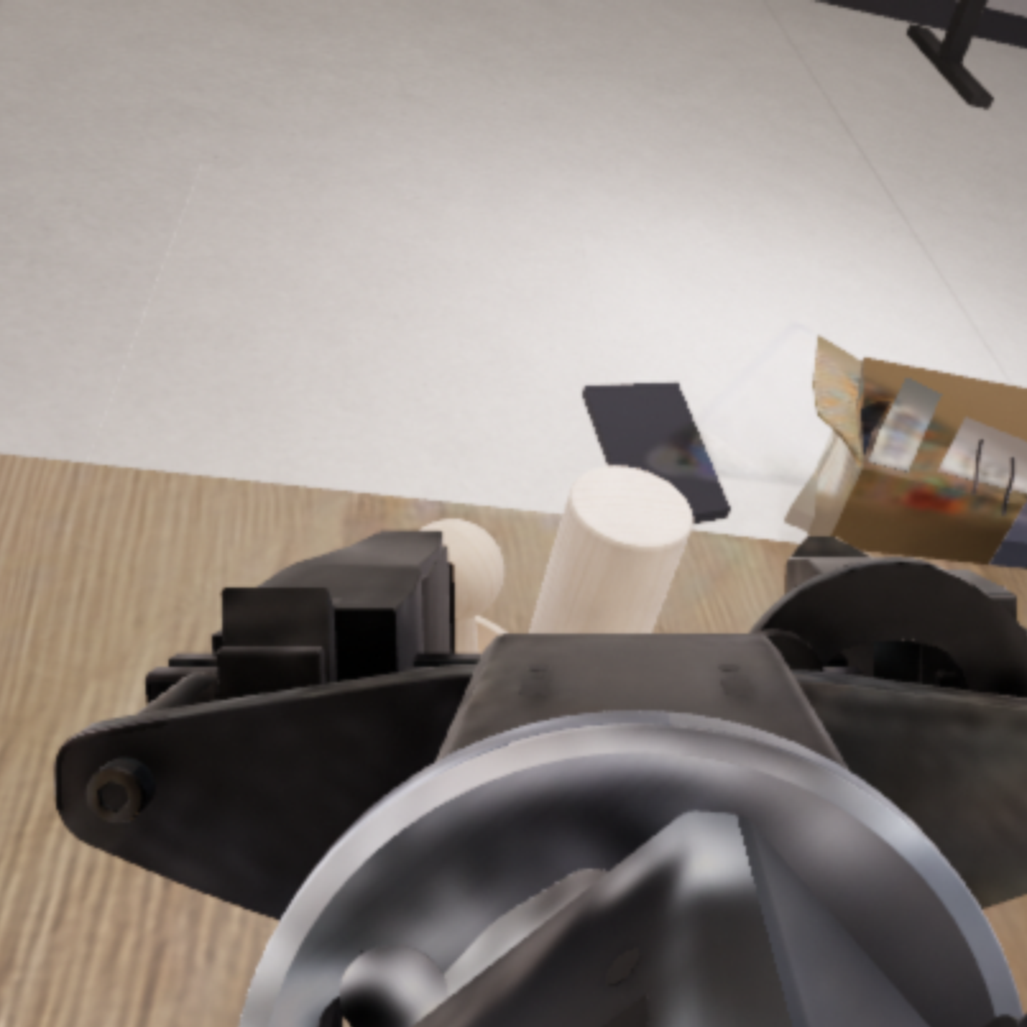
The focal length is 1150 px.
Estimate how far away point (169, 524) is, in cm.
34.7
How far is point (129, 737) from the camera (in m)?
0.102
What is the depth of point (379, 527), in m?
0.368
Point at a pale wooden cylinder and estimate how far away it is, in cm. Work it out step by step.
Location: (622, 519)
Edges: (554, 542), (673, 577)
Apparent size = √((673 - 554)² + (577 - 542)²) = 124 px
Physical size ≈ 2.8 cm
Distance from the camera = focal length × physical size / apparent size = 1150 × 2.8 / 124 = 26.0 cm
